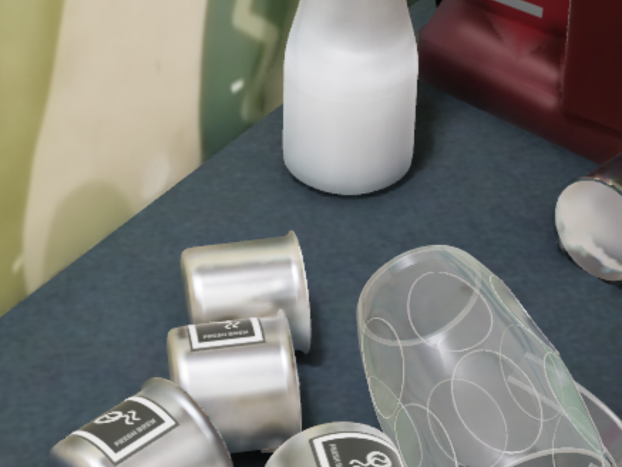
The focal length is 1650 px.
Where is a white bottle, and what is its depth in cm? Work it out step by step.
Location: (357, 100)
Edges: (288, 33), (413, 33)
Apparent size = 413 − 288 = 125 px
True size ≈ 5.9 cm
Depth = focal length × true size / apparent size = 1650 × 5.9 / 125 = 77.9 cm
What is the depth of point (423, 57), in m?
0.883
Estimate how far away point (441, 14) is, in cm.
86.8
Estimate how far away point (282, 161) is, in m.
0.841
